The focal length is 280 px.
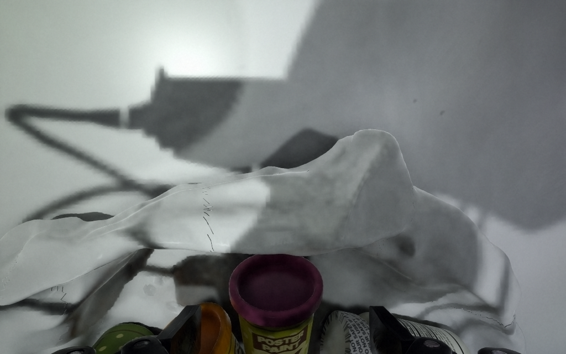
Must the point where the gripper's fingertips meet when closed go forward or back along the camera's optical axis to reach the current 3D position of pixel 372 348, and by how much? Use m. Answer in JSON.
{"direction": "back", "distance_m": 0.019}

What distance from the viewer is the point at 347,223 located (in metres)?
0.101

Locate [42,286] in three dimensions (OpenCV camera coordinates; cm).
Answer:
(-9.2, 4.2, 10.6)

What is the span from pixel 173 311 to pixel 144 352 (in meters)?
0.095

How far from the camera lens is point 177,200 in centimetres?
13.3

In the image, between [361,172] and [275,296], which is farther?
[275,296]

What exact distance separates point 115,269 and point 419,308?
183 millimetres

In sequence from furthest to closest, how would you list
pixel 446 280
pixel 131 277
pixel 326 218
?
pixel 131 277
pixel 446 280
pixel 326 218

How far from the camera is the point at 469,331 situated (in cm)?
18.4

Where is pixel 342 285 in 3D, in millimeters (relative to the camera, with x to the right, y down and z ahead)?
(39, 70, 181)

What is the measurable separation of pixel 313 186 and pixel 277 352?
0.288ft

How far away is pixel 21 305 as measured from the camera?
0.390 ft

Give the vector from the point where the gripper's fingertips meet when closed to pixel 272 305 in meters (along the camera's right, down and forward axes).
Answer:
(-0.006, -0.009, -0.006)

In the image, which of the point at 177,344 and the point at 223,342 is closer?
the point at 177,344

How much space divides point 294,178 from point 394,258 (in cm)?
6.1

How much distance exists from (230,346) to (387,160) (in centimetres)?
12.9

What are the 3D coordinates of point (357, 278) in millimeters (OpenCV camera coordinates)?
(49, 66, 181)

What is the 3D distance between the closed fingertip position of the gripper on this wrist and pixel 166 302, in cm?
7.7

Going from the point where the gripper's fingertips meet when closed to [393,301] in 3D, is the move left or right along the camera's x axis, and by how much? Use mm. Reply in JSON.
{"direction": "right", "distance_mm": 70}

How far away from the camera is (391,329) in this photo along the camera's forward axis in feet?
0.364

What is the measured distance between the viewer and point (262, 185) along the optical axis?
5.23 inches

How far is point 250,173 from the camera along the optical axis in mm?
152

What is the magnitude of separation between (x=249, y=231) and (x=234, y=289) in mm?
49

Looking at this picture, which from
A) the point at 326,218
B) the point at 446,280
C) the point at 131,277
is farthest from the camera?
the point at 131,277

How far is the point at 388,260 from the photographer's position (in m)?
0.136

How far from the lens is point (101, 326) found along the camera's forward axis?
0.555ft

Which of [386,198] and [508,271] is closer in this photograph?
[386,198]
